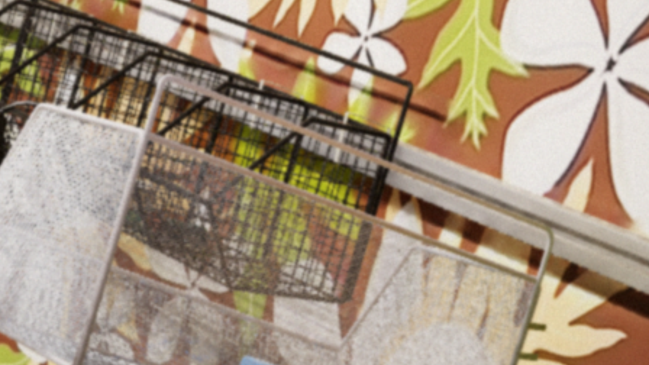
### I'd like to know the distance between the spot at pixel 484,35 and the black wire basket located at 370,131.
Approx. 0.11m.

### Is the gap between the camera and the spot at pixel 558,290 smaller than 0.72m?
Nope.

### How far off is the black wire basket located at 370,131 from whoever took this picture?
Approx. 1.73m.

### Is the spot at pixel 565,210 less than 0.8m away from where the picture was taken?
Nope.

### the camera and the spot at pixel 646,5 more than 0.9m apart?
Yep.

### What's the distance between the spot at pixel 564,126 and the spot at pixel 646,5?
Approx. 0.10m.

